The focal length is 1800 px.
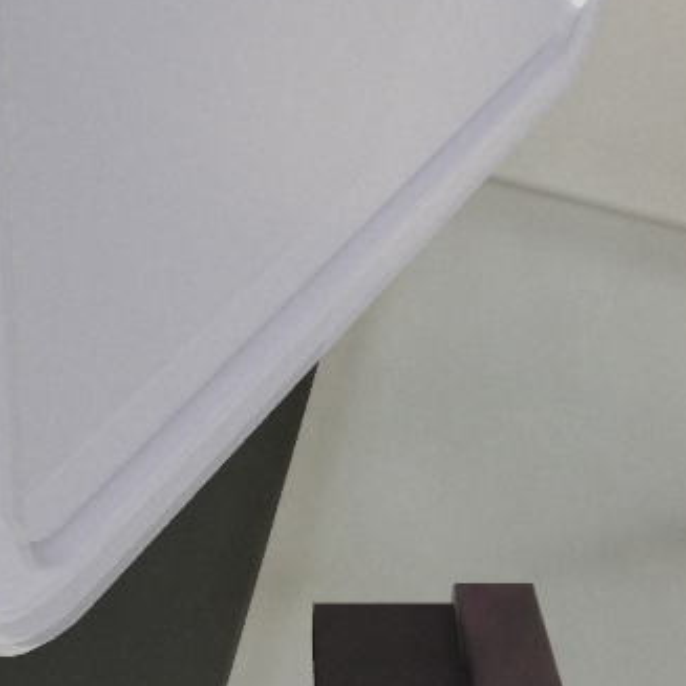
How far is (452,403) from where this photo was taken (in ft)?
1.697

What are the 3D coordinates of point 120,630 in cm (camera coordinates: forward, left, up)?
(45.5, 5.6, -7.3)

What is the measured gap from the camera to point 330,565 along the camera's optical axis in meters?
0.528

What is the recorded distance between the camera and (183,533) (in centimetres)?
47.5

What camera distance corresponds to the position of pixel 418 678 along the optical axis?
92 mm

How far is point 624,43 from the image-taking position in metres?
0.504

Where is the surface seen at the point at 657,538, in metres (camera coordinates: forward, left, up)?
(0.496, -0.085, -0.053)

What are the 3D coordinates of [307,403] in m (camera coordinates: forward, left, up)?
(0.532, 0.011, -0.018)

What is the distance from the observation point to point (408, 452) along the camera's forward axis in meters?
0.521

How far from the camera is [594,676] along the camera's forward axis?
19.72 inches

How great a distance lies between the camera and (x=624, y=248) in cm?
50.2

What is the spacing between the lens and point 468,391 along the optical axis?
0.516 m
